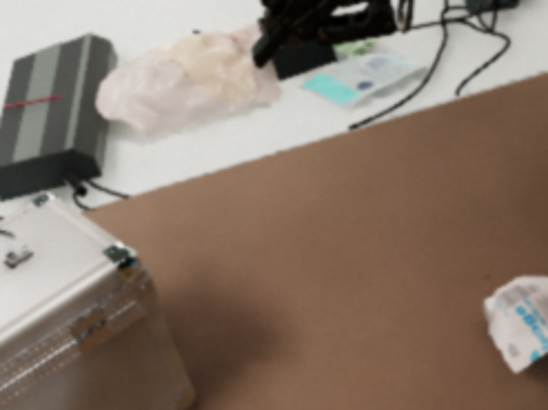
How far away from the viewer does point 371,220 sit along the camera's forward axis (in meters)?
1.317

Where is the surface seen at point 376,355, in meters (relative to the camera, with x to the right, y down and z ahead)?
(0.082, 0.122, 1.158)

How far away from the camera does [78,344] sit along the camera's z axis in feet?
3.529

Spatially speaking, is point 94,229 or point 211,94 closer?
point 94,229

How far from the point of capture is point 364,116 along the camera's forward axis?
1.483 metres

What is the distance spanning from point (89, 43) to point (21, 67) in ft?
0.288

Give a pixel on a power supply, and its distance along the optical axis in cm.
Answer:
[74, 140], 152.5 cm

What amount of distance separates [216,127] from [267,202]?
7.42 inches

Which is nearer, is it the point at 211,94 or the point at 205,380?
the point at 205,380

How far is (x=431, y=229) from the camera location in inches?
50.39

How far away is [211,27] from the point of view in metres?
1.761

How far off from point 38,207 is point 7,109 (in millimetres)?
478

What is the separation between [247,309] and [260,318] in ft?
0.069

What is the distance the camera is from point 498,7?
1.563 m

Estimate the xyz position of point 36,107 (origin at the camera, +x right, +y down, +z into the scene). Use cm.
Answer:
(-26.7, -11.0, 161.1)

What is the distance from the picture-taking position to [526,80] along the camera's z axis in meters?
1.443

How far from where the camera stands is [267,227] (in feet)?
4.449
